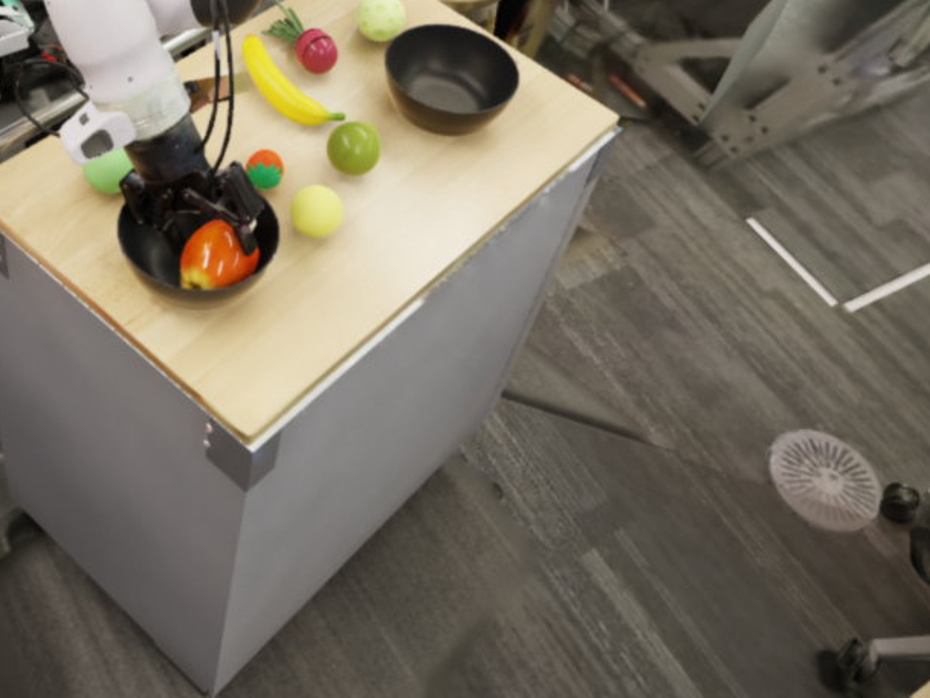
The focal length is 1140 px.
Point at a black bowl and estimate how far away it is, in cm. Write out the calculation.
Pixel: (452, 63)
Opposite edges: (386, 80), (519, 80)
Size in pixels = 519 − 386 = 133 px
Real size ≈ 17.2 cm
Distance from the camera = focal length × real size / size in pixels = 1140 × 17.2 / 133 = 147.4 cm
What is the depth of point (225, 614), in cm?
144.3
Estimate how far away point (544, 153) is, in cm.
144.7
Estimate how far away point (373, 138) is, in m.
1.339
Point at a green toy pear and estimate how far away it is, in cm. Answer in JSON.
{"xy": [345, 141], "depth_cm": 133.0}
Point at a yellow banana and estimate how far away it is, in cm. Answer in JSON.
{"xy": [271, 80], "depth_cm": 141.4}
